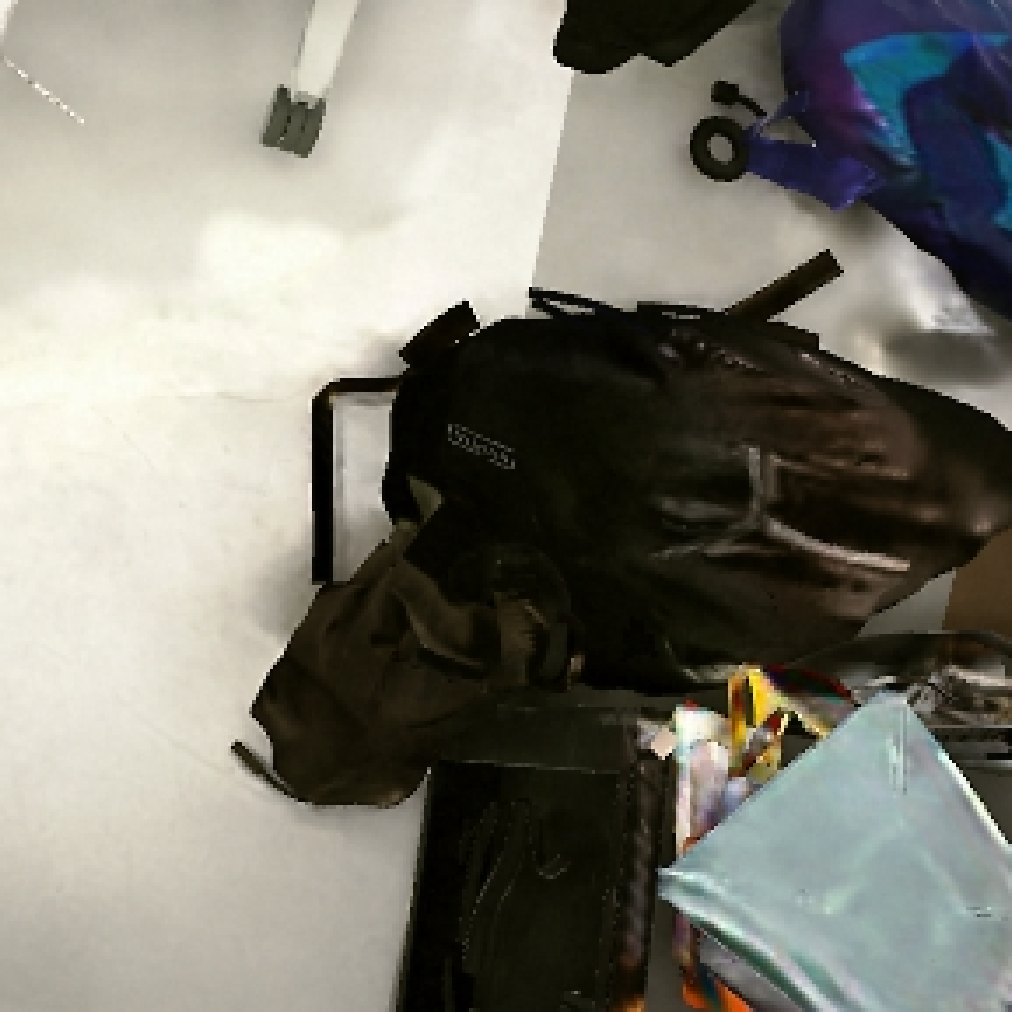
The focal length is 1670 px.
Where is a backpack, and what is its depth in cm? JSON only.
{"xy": [684, 488], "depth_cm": 120.0}
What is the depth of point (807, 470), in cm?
119.5
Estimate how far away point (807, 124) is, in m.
1.613
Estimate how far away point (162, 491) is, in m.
1.498
